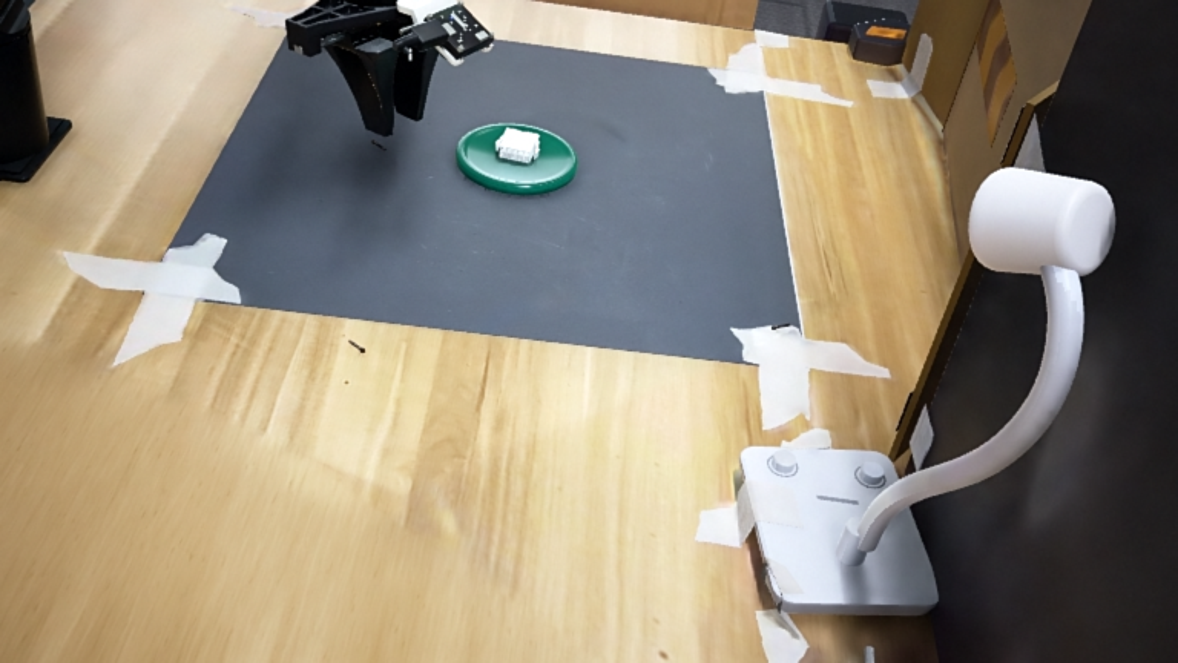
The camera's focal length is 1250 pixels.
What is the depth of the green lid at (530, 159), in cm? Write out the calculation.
Physical size ~ 8.9 cm
Edges: (455, 159), (578, 159)
Apparent size = 578 - 455 = 123 px
Distance from the camera = focal length * physical size / apparent size = 1250 * 8.9 / 123 = 90.4 cm
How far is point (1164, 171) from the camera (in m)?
0.436
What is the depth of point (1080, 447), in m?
0.472
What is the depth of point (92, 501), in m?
0.610
